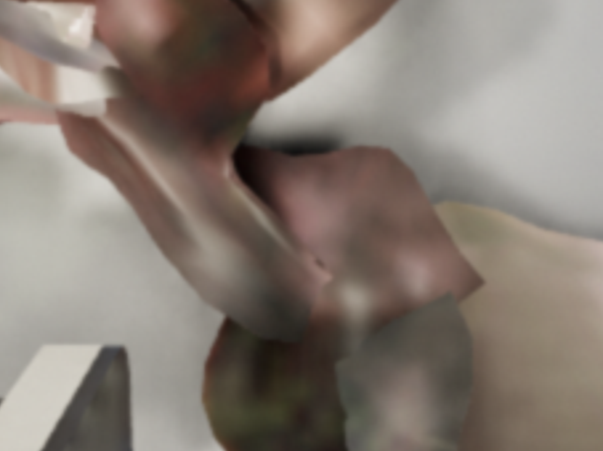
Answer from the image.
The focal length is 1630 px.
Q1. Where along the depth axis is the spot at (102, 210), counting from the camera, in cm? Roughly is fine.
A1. The depth is 16 centimetres.

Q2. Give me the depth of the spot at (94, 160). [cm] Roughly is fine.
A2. 14 centimetres.

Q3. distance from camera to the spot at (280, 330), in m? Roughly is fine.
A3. It's roughly 0.15 metres from the lens.

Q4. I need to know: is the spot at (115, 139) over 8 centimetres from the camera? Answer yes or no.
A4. yes

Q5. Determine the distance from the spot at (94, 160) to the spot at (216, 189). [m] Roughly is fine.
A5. Around 0.01 metres, point to point.

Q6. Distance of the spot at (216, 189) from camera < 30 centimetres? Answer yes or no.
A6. yes

